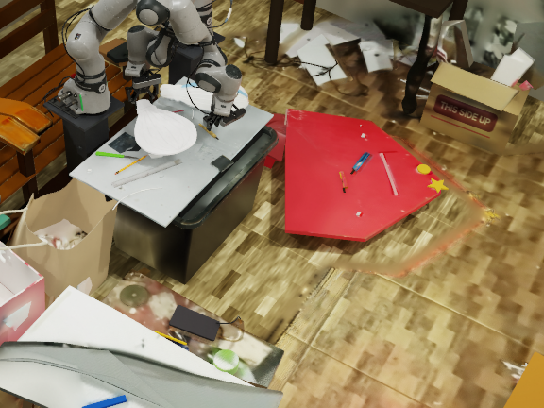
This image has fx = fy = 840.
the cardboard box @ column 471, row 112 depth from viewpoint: 4.3 metres.
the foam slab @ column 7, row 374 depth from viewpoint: 2.6 metres.
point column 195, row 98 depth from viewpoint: 3.7 metres.
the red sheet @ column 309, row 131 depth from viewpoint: 4.2 metres.
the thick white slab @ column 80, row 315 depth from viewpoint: 2.8 metres.
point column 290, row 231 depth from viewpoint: 3.7 metres.
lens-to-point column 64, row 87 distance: 3.4 metres.
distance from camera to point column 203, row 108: 3.6 metres.
